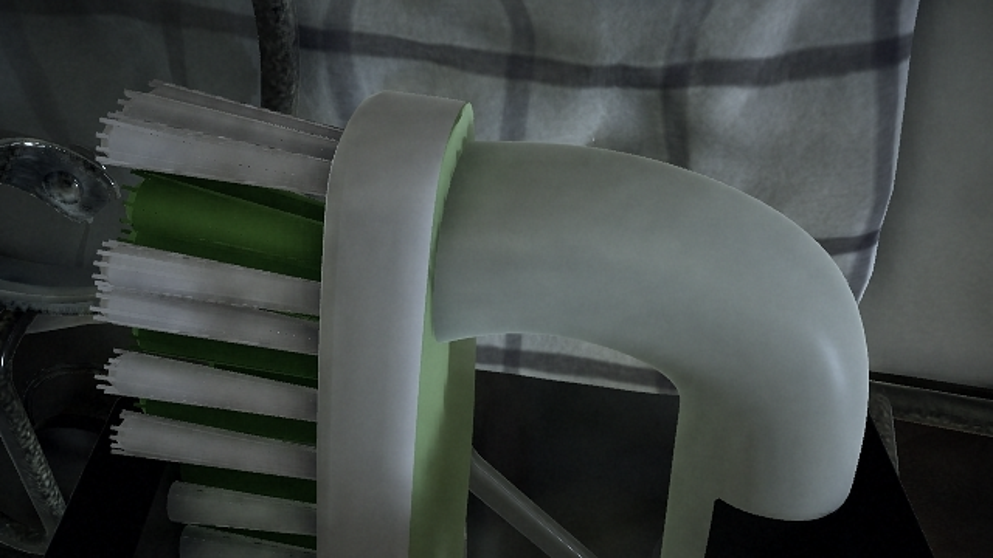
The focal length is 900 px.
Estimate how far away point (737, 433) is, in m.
0.072
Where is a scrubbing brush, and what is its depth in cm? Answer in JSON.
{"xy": [311, 365], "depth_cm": 7.9}
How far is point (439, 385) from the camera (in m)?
0.078
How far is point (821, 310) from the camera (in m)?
0.068
